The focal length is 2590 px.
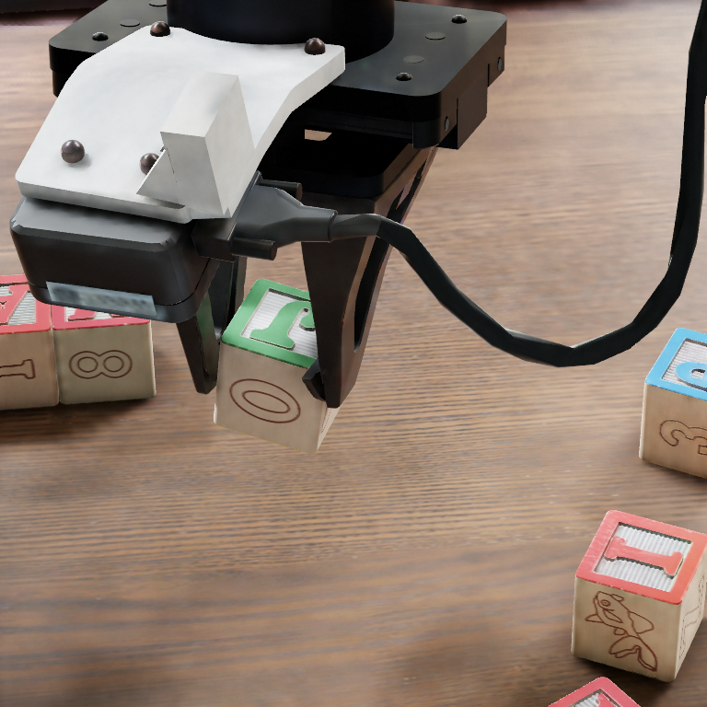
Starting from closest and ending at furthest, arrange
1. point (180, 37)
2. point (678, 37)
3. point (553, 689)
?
point (180, 37), point (553, 689), point (678, 37)

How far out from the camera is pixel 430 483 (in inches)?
30.51

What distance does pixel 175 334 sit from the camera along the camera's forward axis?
0.834m

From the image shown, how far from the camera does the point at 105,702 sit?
0.706 metres

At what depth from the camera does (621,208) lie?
886mm

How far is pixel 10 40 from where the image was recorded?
0.977 meters

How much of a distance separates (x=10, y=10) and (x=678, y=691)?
0.424m

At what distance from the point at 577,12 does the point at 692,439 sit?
0.886ft

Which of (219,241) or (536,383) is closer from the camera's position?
(219,241)

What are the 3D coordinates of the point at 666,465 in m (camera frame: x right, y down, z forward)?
(0.094, 0.034, 0.778)

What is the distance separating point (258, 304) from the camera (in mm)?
695

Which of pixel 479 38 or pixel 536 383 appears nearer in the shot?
pixel 479 38

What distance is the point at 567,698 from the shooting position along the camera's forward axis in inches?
26.10

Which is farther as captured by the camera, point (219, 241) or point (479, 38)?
point (479, 38)

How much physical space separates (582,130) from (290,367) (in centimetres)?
27.7

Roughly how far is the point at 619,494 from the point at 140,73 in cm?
23.7

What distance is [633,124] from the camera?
3.040 ft

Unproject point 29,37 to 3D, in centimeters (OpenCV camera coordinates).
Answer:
(-12.2, -12.0, 97.8)

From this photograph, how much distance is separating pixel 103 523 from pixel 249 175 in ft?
0.690

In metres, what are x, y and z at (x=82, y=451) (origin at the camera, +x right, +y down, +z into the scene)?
(-0.083, 0.030, 0.789)

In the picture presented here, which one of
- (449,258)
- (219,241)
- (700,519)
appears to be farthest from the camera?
(449,258)

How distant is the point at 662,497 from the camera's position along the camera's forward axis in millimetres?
769

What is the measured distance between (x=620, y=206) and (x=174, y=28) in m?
0.292
